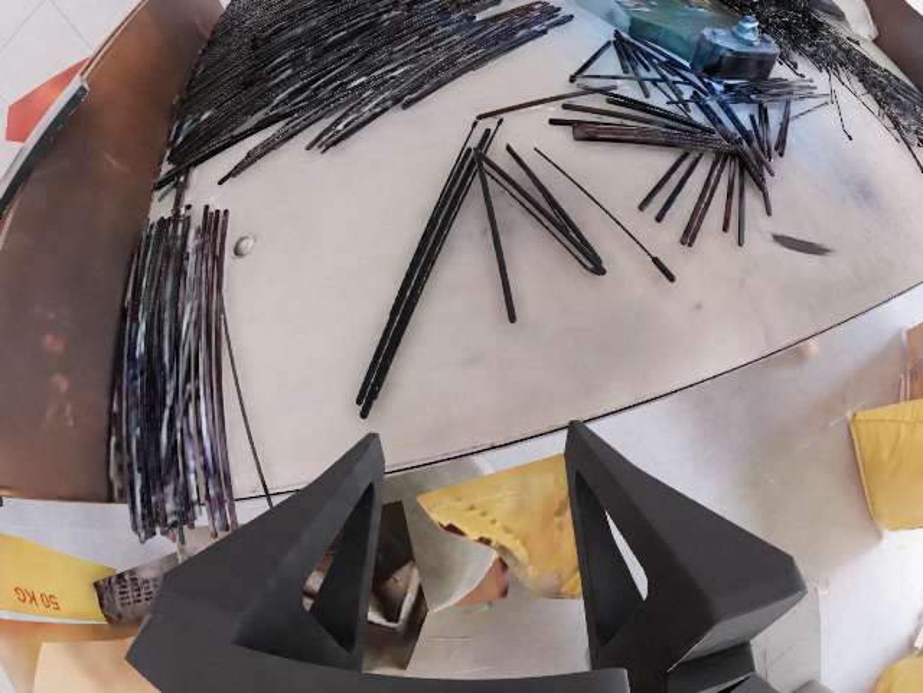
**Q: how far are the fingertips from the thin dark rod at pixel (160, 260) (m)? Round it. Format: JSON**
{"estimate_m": 0.24}

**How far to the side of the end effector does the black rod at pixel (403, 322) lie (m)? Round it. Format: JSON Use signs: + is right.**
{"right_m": -0.03}

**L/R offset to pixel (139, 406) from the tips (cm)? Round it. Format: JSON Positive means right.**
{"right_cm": -20}

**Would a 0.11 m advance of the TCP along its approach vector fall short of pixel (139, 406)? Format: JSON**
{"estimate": false}

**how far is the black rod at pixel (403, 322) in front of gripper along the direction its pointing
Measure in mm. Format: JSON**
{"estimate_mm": 78}

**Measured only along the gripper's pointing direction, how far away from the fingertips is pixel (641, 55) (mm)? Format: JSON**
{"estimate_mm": 227}

